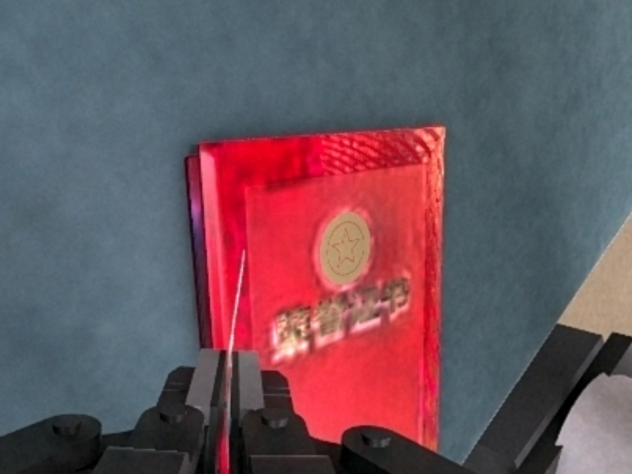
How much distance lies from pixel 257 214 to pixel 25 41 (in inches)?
4.22

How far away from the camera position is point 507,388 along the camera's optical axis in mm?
428

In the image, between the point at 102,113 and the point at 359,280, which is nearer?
the point at 102,113

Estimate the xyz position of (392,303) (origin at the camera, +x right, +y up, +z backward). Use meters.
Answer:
(0.039, -0.035, -0.316)

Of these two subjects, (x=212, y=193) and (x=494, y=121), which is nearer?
(x=212, y=193)

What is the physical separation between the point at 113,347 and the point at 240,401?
0.118 meters

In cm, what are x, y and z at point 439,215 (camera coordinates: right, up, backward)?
(6.5, 1.1, -33.2)

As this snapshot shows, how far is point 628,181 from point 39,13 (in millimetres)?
459

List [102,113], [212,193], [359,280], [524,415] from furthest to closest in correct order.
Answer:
1. [524,415]
2. [359,280]
3. [212,193]
4. [102,113]

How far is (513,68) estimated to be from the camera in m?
0.372

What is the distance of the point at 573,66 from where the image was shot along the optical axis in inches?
16.46

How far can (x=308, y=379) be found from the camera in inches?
11.13

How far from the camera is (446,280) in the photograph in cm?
36.0

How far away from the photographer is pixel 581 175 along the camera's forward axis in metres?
0.449

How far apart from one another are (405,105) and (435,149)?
28 millimetres

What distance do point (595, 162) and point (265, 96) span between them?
0.304 m

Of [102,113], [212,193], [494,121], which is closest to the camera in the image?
[102,113]

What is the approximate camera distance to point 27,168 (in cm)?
19.1

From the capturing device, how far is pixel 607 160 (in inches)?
18.65

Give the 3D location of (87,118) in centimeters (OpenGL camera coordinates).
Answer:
(-8.0, 4.1, -20.2)

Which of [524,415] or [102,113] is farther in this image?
[524,415]

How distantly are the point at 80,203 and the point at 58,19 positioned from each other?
0.061 metres

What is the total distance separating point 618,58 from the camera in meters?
0.459
